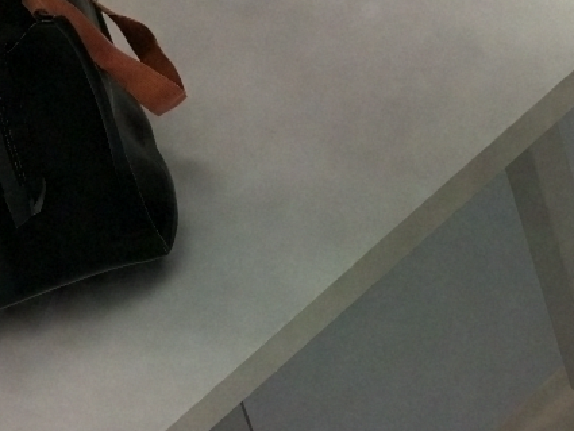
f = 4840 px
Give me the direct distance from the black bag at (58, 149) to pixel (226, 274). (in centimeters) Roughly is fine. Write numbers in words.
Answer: Fourteen centimetres.
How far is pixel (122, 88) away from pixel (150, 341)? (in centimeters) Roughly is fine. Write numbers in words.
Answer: Twenty-six centimetres.
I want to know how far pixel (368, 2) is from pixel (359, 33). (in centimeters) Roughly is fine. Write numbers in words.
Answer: Four centimetres.
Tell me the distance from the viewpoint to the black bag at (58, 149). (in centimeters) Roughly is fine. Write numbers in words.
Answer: Three hundred sixteen centimetres.
